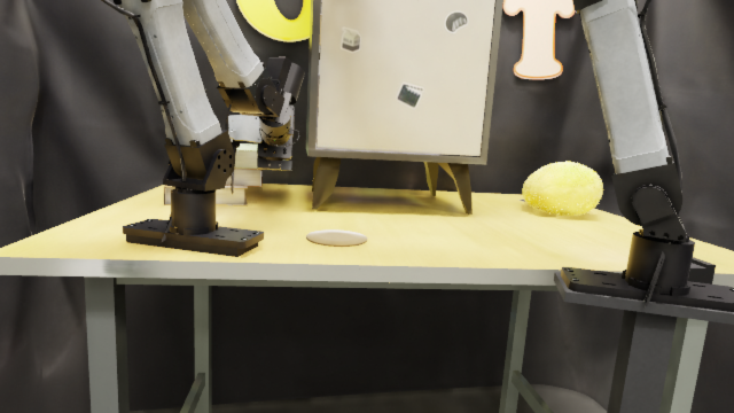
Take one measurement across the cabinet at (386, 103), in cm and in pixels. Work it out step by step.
Actual size ≈ 39.7 cm
Edge pixels: (307, 101), (491, 107)
Size in the image = √((491 - 307)² + (107 - 101)²) = 184 px
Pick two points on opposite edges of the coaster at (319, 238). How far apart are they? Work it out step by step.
Actual size ≈ 10.1 cm
Edge pixels: (306, 238), (366, 238)
Size in the image = 366 - 306 = 60 px
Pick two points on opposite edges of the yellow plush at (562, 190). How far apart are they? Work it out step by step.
Actual size ≈ 12.9 cm
Edge pixels: (562, 162), (562, 215)
Size in the image = 215 - 162 = 53 px
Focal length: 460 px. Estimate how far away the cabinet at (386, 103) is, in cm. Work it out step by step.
Distance from the camera = focal length · actual size / size in the image = 460 · 39.7 / 184 = 99.2 cm
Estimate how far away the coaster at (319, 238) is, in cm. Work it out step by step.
Distance from the camera = focal length · actual size / size in the image = 460 · 10.1 / 60 = 77.4 cm
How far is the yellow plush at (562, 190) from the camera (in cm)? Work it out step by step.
Distance from the camera = focal length · actual size / size in the image = 460 · 12.9 / 53 = 112.0 cm
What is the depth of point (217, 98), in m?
1.341
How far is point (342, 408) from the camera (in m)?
1.540
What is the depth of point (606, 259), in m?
0.738
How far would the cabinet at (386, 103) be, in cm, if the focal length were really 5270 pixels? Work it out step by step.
Distance from the camera = focal length · actual size / size in the image = 5270 · 39.7 / 184 = 1137.1 cm
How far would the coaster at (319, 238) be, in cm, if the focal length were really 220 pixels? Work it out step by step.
Distance from the camera = focal length · actual size / size in the image = 220 · 10.1 / 60 = 37.0 cm
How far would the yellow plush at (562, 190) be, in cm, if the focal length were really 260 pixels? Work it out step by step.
Distance from the camera = focal length · actual size / size in the image = 260 · 12.9 / 53 = 63.3 cm
